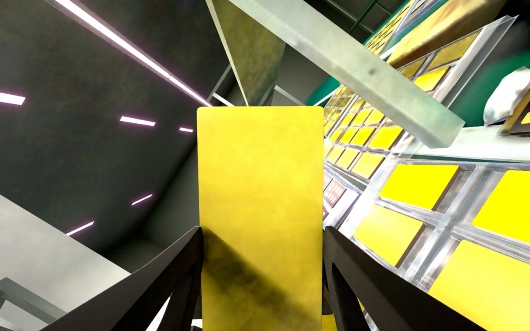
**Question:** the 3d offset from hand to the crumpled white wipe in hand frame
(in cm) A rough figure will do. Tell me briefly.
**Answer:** Move 30 centimeters right, 2 centimeters up and 22 centimeters forward.

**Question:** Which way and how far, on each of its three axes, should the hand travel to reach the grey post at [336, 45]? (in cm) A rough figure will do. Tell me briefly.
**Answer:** Shift 10 centimeters right, 7 centimeters up and 31 centimeters forward.

